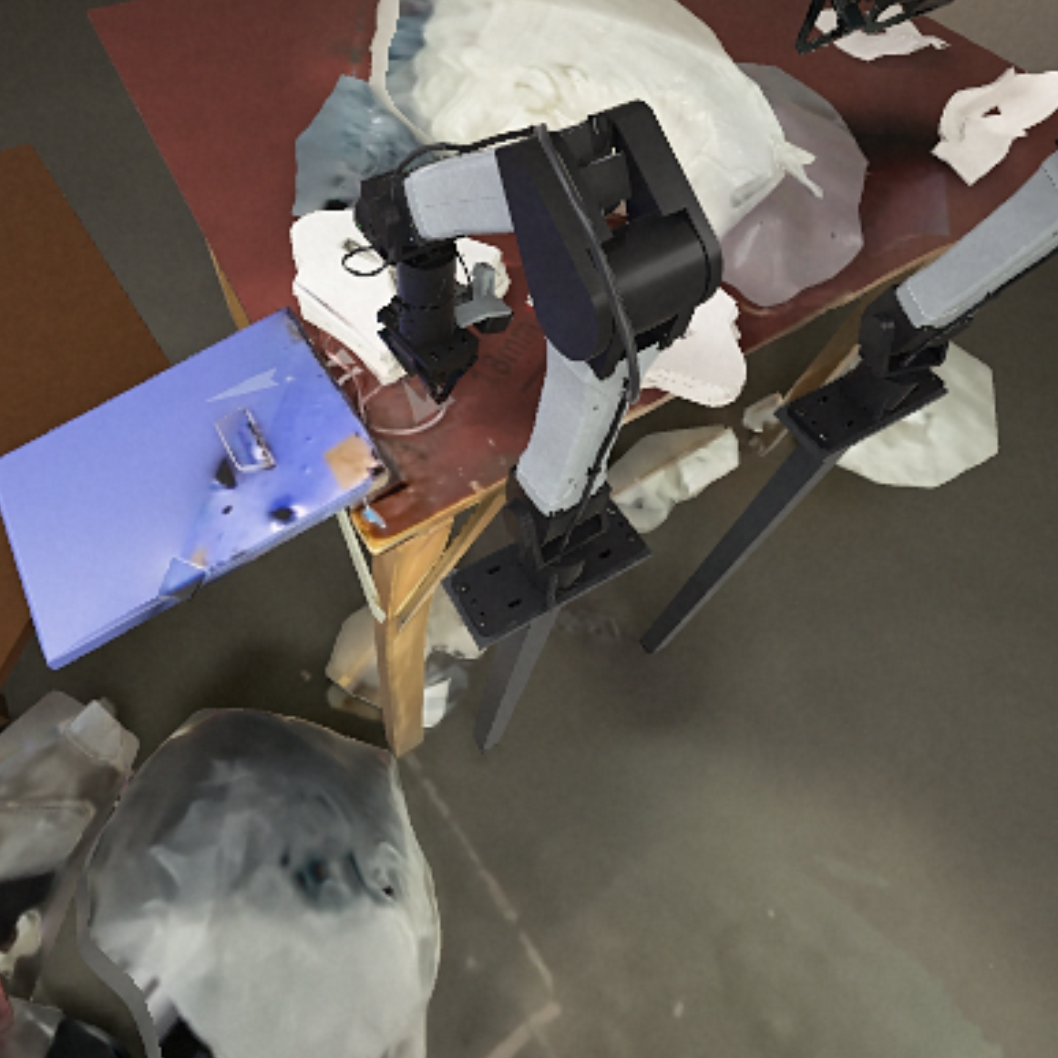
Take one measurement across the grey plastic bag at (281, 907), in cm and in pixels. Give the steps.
True size ≈ 58.5 cm
Opposite edges: (77, 907), (437, 907)
Apparent size = 437 - 77 = 360 px
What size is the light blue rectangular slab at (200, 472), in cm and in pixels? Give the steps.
True size ≈ 38.0 cm
Opposite edges: (19, 568), (347, 395)
Apparent size = √((347 - 19)² + (568 - 395)²) = 371 px
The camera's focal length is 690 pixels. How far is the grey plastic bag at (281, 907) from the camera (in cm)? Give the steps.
Depth = focal length · true size / apparent size = 690 · 58.5 / 360 = 112.1 cm
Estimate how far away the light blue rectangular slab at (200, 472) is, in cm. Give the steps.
Depth = focal length · true size / apparent size = 690 · 38.0 / 371 = 70.7 cm
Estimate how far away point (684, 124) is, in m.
0.897
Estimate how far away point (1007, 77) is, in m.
1.081
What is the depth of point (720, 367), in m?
0.817
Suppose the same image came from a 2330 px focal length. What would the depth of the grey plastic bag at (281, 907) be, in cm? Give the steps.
Depth = focal length · true size / apparent size = 2330 · 58.5 / 360 = 378.6 cm
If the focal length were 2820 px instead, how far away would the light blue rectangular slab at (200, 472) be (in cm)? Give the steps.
Depth = focal length · true size / apparent size = 2820 · 38.0 / 371 = 288.8 cm
